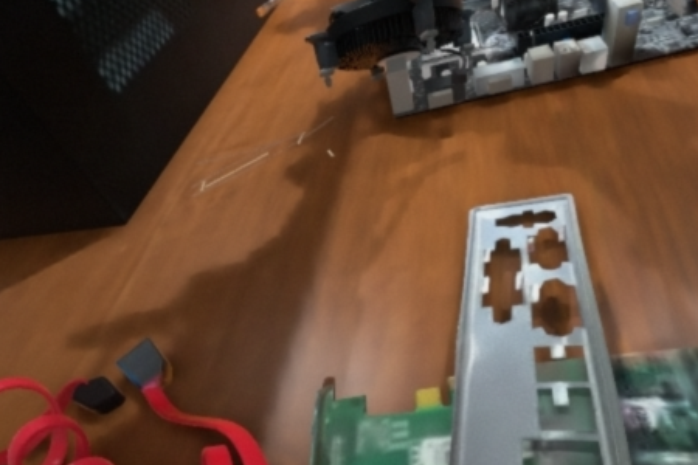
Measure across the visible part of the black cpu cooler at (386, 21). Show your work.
True size: about 10.5 cm
Opposite edges: (304, 39), (463, 6)
Size in the image = sqrt((463 - 304)^2 + (39 - 6)^2) = 162 px
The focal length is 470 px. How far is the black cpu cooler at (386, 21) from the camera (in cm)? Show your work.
Depth = focal length * true size / size in the image = 470 * 10.5 / 162 = 30.5 cm
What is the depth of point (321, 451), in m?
0.160
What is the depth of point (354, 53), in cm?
31.3
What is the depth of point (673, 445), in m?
0.130
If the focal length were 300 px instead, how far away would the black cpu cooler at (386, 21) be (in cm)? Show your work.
Depth = focal length * true size / size in the image = 300 * 10.5 / 162 = 19.4 cm
